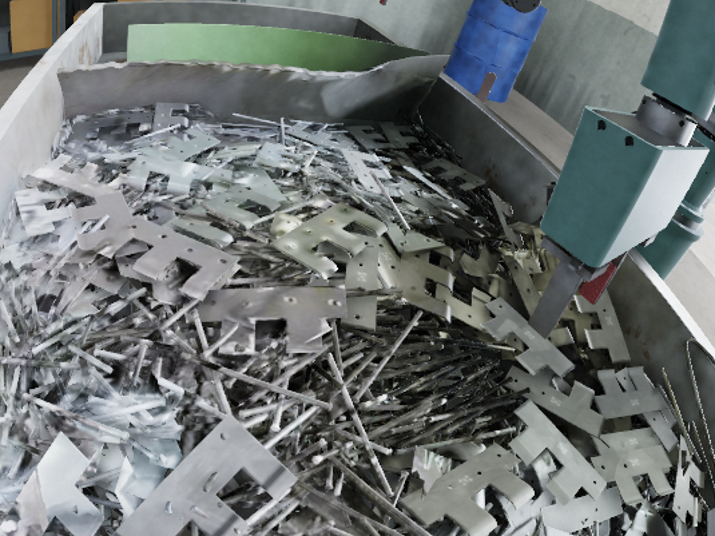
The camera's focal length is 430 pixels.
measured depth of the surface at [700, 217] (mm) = 484
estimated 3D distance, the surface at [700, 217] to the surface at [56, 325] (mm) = 751
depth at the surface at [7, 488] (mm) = 170
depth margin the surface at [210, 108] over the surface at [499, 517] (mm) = 373
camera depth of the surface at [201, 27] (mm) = 545
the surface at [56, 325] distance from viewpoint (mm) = 249
